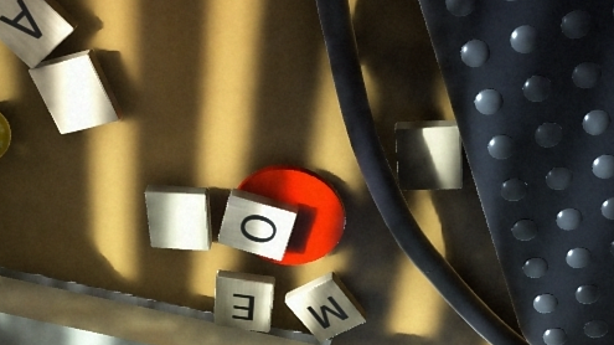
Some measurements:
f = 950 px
width of the letter tile at <271, 225>: 2.0 centimeters.
camera depth of the black cable at <383, 190>: 25.9 centimeters.
